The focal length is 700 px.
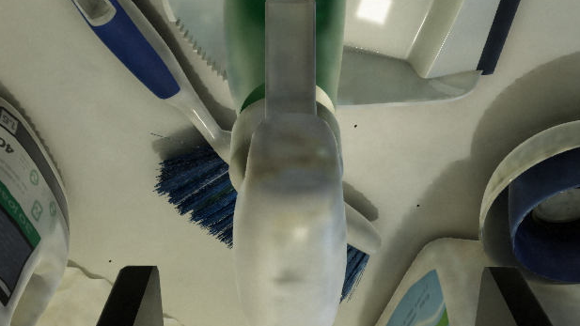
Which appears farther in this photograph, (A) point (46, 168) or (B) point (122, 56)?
(A) point (46, 168)

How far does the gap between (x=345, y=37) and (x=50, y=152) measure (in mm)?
223

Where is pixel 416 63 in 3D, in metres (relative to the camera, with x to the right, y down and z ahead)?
(0.078, -0.061, 0.428)

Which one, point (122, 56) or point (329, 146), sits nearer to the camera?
point (329, 146)

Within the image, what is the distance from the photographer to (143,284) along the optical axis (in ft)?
0.408

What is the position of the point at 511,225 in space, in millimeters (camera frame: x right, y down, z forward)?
(146, 42, 460)

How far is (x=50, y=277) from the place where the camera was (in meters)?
0.485

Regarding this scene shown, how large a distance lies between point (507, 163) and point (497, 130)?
0.112 feet

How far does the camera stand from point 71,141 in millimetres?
482

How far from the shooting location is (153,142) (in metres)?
0.482

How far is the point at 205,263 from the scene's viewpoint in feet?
1.879

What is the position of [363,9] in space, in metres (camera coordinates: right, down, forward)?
(0.043, -0.090, 0.409)

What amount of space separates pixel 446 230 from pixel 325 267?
0.413m

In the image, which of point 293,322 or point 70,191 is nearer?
point 293,322

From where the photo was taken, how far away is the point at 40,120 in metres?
0.469

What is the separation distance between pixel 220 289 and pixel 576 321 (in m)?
0.282

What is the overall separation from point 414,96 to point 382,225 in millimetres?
146

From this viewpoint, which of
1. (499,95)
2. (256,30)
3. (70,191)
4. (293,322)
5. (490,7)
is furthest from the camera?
(70,191)

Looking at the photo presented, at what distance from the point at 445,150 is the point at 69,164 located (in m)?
0.266

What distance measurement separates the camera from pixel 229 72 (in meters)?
0.239

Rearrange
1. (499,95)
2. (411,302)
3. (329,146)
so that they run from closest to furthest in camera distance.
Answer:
(329,146), (499,95), (411,302)

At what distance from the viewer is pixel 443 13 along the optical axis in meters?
0.403

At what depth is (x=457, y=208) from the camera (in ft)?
1.735
